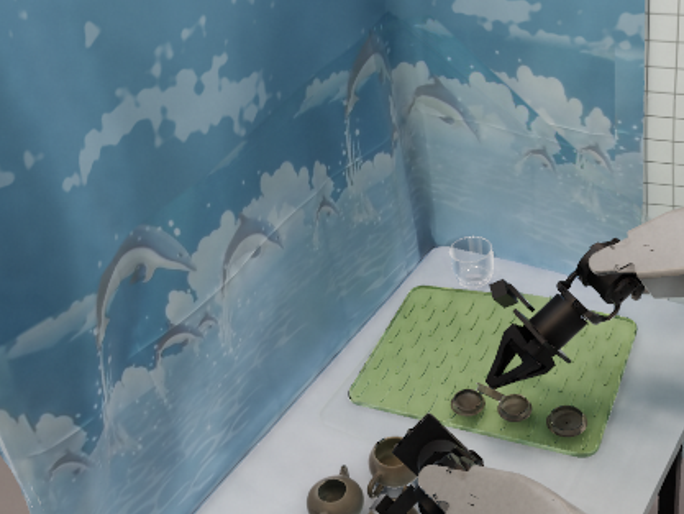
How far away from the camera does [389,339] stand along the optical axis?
1529mm

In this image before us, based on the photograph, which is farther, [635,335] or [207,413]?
[635,335]

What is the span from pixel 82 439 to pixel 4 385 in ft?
0.426

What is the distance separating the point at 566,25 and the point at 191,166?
0.590 metres

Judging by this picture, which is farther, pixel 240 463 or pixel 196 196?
pixel 240 463

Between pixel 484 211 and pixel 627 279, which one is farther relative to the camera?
pixel 484 211

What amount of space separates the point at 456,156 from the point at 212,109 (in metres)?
0.565

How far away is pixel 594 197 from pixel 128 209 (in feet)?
2.522

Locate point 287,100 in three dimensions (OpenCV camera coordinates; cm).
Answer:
(-7.9, -22.8, 130.1)

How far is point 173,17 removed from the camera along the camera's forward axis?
3.546 ft

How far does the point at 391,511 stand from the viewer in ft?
3.520

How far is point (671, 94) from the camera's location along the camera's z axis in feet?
4.215

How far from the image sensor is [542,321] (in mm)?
1191

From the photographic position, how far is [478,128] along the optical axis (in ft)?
5.022

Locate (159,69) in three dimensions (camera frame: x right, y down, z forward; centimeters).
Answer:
(-22.3, -22.9, 108.4)

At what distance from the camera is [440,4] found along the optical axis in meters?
1.427

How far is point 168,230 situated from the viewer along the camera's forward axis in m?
1.149

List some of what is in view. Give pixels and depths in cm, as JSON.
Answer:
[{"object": "dark brown teapot lid", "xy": [574, 426], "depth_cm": 128.5}]
